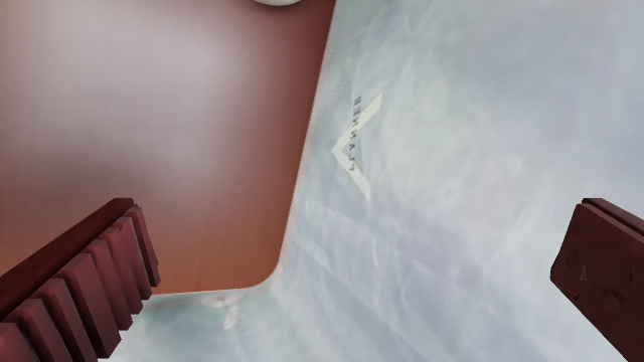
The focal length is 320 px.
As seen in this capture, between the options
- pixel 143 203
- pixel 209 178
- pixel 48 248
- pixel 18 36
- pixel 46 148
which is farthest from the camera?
pixel 209 178

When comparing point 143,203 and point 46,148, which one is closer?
point 46,148

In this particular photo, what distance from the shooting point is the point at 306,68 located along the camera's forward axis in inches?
16.34

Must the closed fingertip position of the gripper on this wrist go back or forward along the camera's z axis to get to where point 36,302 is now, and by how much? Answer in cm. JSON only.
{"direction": "back", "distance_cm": 3.0}

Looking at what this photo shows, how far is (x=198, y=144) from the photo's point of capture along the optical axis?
0.368 meters

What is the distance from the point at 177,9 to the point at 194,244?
0.266 meters

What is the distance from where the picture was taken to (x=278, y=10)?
1.243 feet

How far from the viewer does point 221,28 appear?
1.155 feet

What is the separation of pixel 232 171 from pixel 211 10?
182mm

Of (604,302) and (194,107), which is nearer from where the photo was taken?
(604,302)

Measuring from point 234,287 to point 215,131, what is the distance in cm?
21.5

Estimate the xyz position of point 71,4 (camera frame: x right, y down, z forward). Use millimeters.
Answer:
(-226, -159, 284)

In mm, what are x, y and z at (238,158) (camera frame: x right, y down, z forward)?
(-104, -28, 396)

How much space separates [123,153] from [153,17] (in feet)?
0.466

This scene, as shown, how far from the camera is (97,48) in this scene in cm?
30.1

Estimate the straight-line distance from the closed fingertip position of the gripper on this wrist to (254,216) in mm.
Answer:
369

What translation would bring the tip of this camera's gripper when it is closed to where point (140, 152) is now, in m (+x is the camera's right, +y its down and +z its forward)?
(-0.203, -0.045, 0.267)

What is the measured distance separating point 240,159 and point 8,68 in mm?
222

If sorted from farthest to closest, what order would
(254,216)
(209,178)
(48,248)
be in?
(254,216), (209,178), (48,248)

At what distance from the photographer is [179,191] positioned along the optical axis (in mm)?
369

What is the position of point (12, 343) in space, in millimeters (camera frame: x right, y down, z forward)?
(-38, 20, 39)

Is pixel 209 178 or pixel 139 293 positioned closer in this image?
pixel 139 293

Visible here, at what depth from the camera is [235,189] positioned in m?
0.404

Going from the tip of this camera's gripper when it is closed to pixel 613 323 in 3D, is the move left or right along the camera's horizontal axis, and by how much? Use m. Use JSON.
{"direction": "right", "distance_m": 0.047}

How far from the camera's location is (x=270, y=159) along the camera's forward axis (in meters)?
0.419

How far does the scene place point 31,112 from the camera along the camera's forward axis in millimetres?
287

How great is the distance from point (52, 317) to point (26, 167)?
34.3 cm
